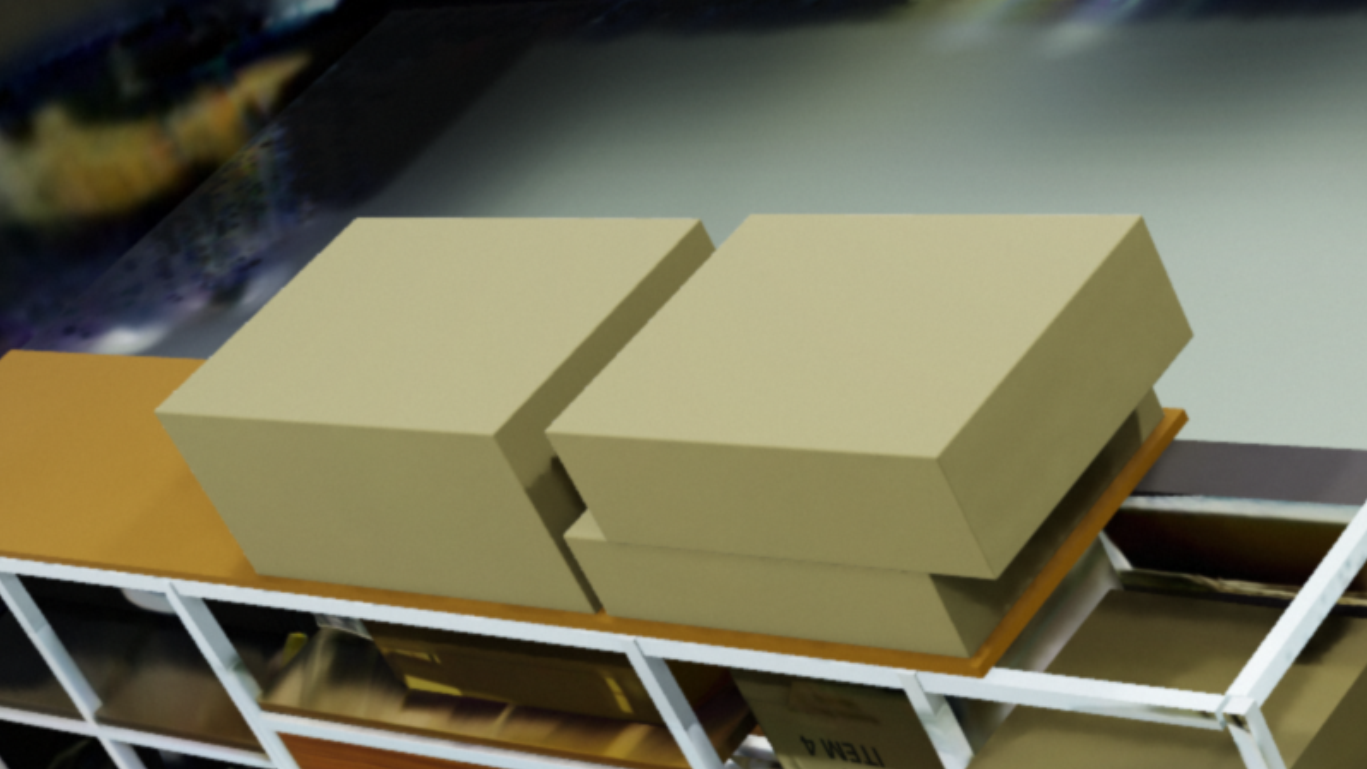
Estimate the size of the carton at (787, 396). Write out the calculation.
True span ≈ 65.0 cm
Opposite edges: (577, 396), (1144, 396)
Span in pixels = 1144 - 577 = 567 px
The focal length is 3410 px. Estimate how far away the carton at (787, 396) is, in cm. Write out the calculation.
Distance = focal length × true span / span in pixels = 3410 × 65.0 / 567 = 390.9 cm
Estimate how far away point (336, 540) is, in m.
4.305
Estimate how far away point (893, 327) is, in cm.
368.9
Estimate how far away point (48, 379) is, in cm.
530.3
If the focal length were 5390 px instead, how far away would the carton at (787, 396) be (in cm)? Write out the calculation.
Distance = focal length × true span / span in pixels = 5390 × 65.0 / 567 = 617.9 cm
